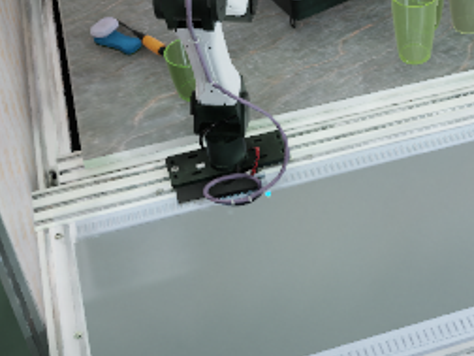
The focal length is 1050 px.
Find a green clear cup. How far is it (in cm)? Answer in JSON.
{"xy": [412, 29], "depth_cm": 184.6}
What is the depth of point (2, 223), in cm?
134.6
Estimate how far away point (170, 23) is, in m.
1.455
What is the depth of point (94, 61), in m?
1.942
